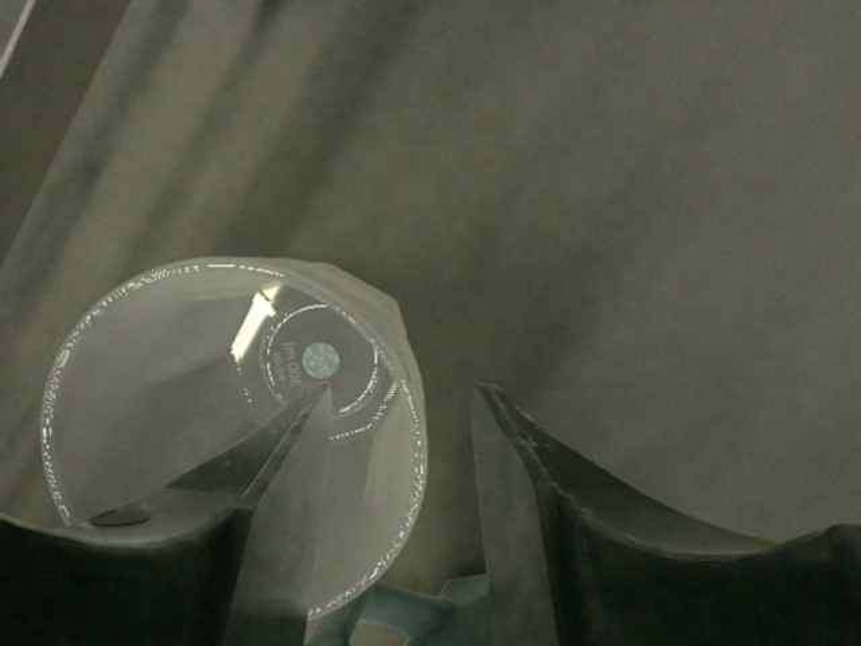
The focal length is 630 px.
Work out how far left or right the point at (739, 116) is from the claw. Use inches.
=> 4.2 inches right
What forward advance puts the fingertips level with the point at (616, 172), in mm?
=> about 88 millimeters
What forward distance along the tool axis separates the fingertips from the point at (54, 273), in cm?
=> about 7.6 centimeters
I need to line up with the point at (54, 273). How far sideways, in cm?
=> 12.6 centimeters left
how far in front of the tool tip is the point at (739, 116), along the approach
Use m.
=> about 0.098 meters
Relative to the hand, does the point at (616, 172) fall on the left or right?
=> right
